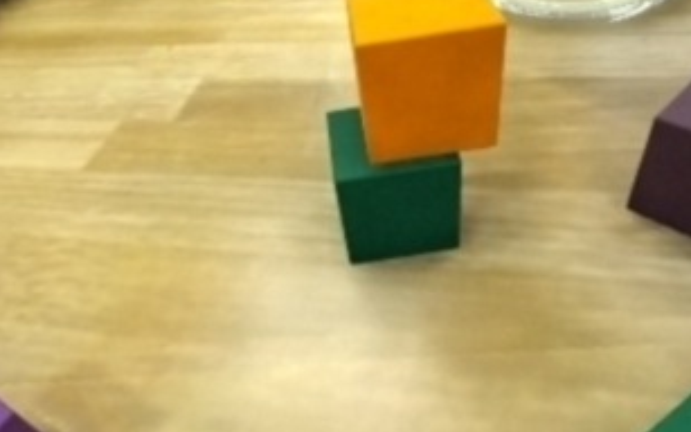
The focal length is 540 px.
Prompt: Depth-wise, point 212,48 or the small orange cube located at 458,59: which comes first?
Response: the small orange cube located at 458,59

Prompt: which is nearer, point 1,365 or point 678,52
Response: point 1,365

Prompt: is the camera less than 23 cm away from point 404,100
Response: yes

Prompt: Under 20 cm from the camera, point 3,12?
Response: no

